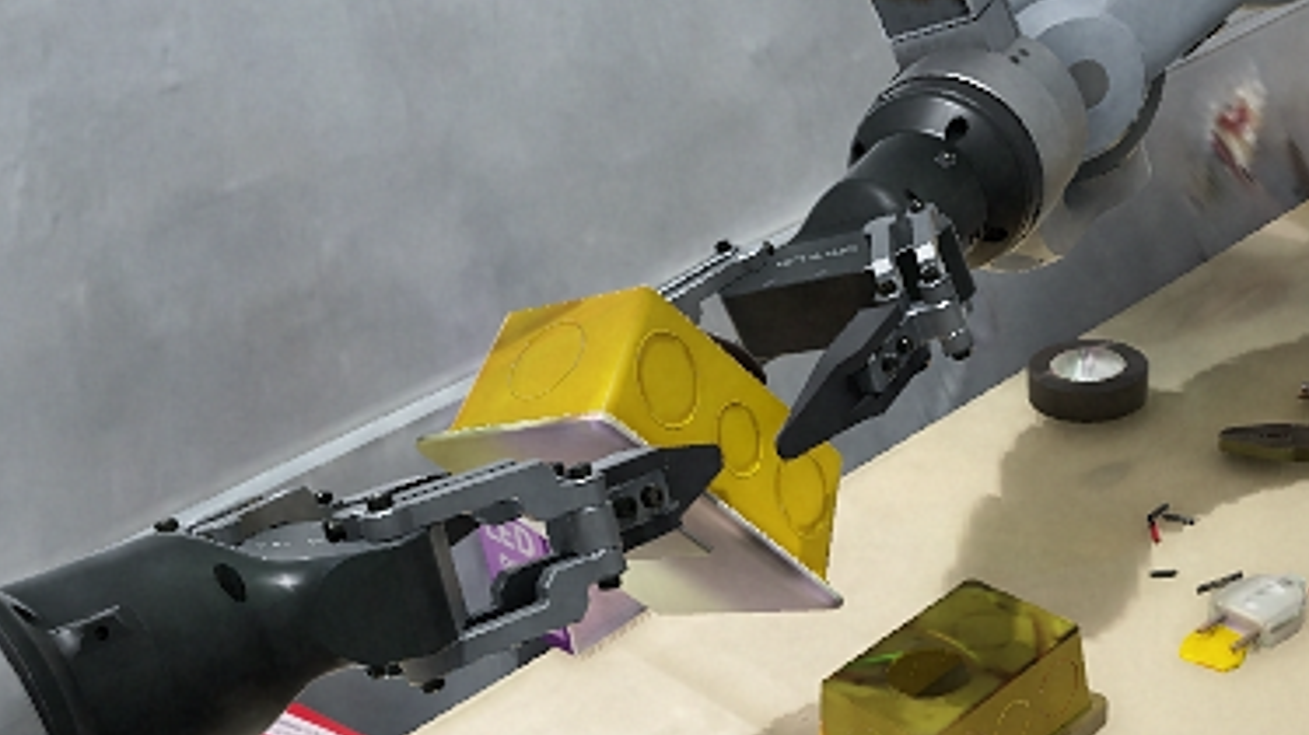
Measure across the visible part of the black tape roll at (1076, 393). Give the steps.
Actual span ≈ 6.5 cm
Opposite edges: (1025, 381), (1148, 381)
Span in the image = 1148 − 1025 = 123 px
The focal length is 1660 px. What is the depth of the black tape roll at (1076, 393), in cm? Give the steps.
Distance from the camera = focal length × actual span ÷ span in the image = 1660 × 6.5 ÷ 123 = 87.7 cm
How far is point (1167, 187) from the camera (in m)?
1.100
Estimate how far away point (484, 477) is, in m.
0.346
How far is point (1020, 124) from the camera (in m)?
0.571
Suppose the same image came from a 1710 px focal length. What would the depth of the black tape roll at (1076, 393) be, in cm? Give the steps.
Distance from the camera = focal length × actual span ÷ span in the image = 1710 × 6.5 ÷ 123 = 90.4 cm
